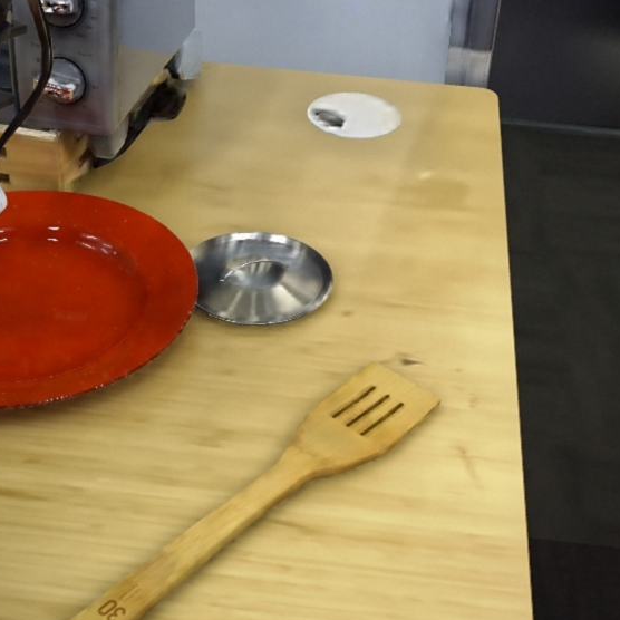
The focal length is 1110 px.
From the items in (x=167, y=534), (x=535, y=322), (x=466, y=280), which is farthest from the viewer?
(x=535, y=322)

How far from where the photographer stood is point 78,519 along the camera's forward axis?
2.151 ft

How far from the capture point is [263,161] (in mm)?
998

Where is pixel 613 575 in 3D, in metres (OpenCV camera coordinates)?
(0.455, 0.398, 1.671)

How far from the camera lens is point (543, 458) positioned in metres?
1.867

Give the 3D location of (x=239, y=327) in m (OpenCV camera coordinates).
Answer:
(-0.051, 0.013, 0.807)

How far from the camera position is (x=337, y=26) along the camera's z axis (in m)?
1.331

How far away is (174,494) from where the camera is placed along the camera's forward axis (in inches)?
26.57

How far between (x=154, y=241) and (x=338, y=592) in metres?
0.339

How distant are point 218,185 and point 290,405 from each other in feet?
0.934

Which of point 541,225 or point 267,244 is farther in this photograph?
point 541,225

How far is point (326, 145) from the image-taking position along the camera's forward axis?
1.027 m

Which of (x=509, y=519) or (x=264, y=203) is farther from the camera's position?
(x=264, y=203)

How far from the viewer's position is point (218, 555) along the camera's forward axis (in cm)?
63.9

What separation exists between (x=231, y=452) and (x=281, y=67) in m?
0.770

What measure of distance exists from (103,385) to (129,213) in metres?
0.205

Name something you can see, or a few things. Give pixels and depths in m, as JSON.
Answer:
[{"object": "wooden spatula", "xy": [318, 442], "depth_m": 0.703}, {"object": "silver pot lid", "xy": [248, 290], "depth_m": 0.827}]

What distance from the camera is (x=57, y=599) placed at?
610mm
